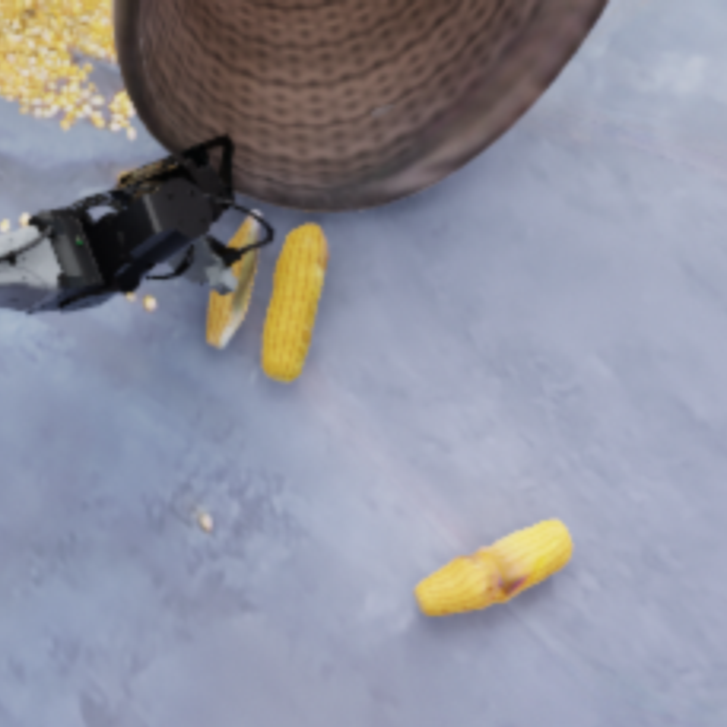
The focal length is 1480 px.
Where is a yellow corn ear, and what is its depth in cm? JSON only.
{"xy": [500, 560], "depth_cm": 149.2}
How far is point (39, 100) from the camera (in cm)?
158.5
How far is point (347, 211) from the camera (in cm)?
156.5
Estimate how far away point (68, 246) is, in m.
1.289
